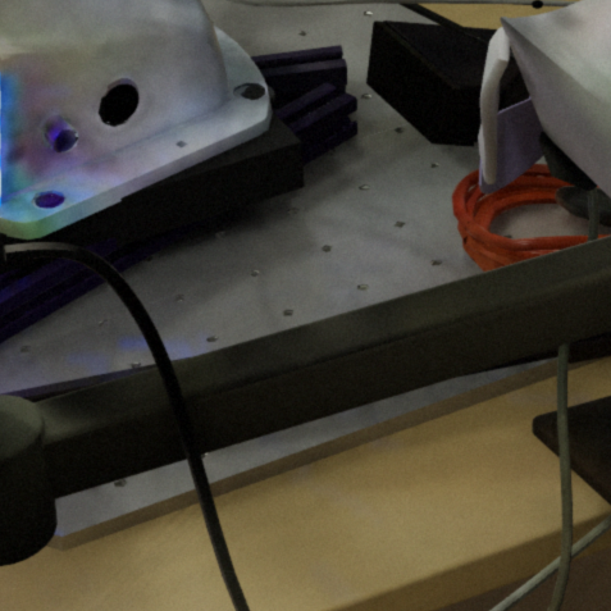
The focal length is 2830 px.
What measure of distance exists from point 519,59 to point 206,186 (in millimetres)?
353

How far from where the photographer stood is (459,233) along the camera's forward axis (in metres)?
1.432

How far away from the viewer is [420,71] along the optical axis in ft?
4.912

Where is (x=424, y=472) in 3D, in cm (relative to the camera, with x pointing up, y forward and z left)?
(-7.6, 129.9, -5.5)

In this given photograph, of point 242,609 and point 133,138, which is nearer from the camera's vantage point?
point 242,609

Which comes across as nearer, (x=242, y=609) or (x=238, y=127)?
(x=242, y=609)

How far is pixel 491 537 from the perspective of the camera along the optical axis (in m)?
1.261

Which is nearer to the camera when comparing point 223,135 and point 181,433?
point 181,433

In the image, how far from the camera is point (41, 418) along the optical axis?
0.850m

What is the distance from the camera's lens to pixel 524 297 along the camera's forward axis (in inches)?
35.69

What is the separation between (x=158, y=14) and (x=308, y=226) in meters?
0.137

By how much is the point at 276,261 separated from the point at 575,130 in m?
0.368

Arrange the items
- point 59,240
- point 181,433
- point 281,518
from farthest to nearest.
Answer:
point 59,240 → point 281,518 → point 181,433

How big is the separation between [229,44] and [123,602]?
0.368 metres

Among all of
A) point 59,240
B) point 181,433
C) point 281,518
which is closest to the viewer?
point 181,433

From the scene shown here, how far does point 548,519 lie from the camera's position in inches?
49.94

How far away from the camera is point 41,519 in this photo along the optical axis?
85.9cm

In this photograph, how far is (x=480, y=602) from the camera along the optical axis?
2290 millimetres

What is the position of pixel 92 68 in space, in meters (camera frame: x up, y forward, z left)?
(0.115, 1.372, 0.103)

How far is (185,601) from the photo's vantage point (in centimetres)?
123.6

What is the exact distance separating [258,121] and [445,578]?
29.1cm

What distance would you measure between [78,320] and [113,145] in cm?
8.9

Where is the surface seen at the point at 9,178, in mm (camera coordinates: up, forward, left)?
(62, 1374, 144)
